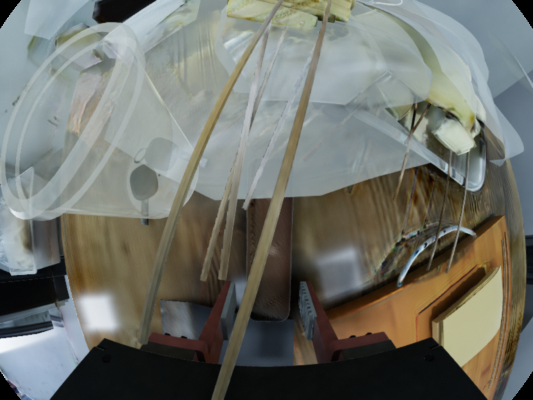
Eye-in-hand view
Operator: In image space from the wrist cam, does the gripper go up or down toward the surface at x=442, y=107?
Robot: up
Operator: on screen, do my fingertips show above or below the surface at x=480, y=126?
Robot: below
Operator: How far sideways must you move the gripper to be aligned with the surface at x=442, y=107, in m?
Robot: right: 0.161 m
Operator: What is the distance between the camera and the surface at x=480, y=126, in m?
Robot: 0.157 m
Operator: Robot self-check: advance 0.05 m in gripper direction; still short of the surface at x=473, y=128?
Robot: no
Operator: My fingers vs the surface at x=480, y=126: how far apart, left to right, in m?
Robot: right: 0.251 m
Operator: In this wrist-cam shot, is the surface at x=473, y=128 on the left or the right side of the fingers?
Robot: right
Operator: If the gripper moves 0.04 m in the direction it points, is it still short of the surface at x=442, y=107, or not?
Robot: no
